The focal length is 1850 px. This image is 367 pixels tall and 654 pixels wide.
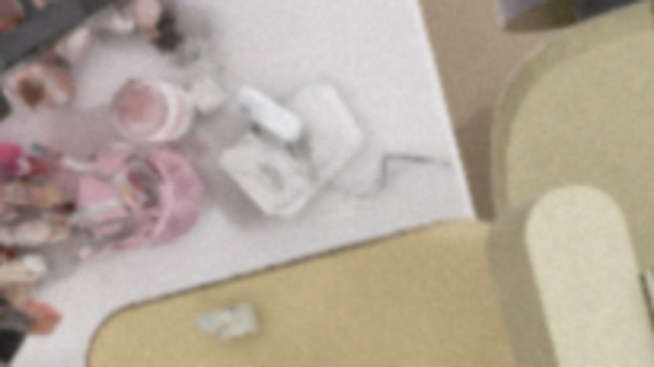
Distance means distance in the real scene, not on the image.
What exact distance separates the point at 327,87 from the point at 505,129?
708mm

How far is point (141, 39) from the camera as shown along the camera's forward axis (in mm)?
1670

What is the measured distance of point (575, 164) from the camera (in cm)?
88.7

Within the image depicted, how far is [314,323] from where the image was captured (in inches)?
53.18

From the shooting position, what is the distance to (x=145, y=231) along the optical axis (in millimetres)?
1600

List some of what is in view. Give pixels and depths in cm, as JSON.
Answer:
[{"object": "white electronic box", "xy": [256, 177], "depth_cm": 160.3}]

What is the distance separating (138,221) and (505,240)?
0.911 metres

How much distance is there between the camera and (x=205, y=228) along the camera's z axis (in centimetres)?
165.3

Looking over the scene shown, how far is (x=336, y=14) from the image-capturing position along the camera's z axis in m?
1.620

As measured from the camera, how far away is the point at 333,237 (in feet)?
5.318

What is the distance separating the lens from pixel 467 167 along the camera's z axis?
2383 mm

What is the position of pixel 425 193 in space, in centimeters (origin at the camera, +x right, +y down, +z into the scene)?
(8.4, 0.8, 159.8)

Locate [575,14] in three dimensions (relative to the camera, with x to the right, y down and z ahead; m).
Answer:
(0.131, -0.089, 1.004)
